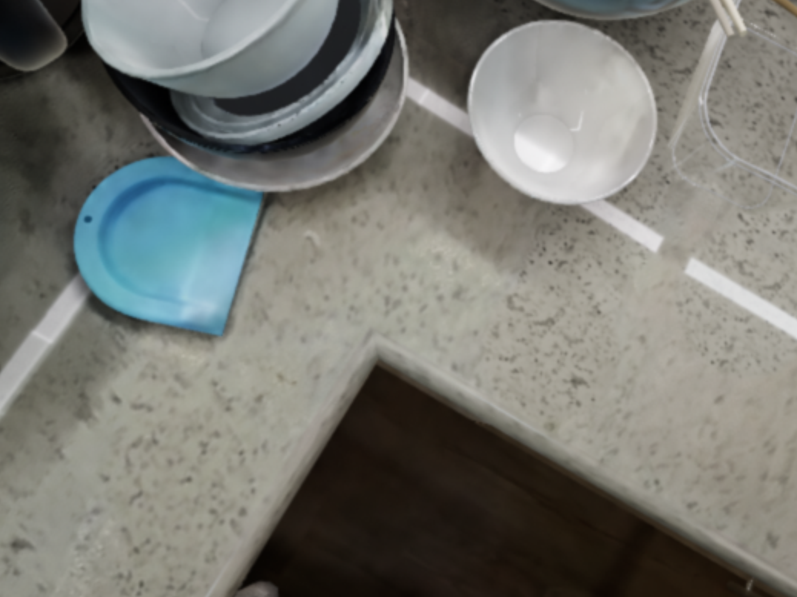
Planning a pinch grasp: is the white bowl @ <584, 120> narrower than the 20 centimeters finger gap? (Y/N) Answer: Y.
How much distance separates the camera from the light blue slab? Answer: Roughly 39.6 centimeters.
